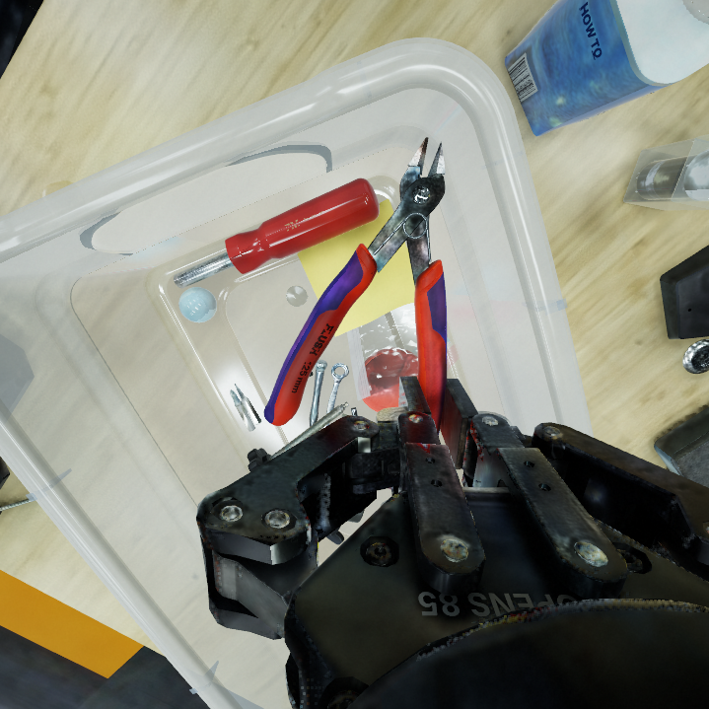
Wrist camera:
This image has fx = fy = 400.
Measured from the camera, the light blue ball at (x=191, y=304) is 286 mm away.
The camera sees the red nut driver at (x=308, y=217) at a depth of 259 mm.
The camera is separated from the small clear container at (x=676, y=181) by 240 mm.
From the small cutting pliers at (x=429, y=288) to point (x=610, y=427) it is 306 mm.
